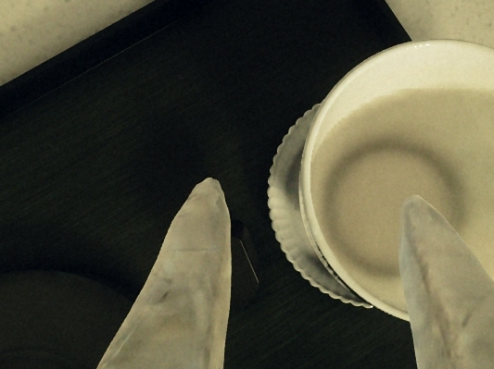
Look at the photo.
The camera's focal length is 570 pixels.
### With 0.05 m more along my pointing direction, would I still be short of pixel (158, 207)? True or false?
True

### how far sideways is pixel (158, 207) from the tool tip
Left: 0.067 m

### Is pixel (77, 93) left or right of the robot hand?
Left

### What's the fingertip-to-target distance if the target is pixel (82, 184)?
Around 0.174 m

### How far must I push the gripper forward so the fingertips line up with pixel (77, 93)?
Around 0.150 m

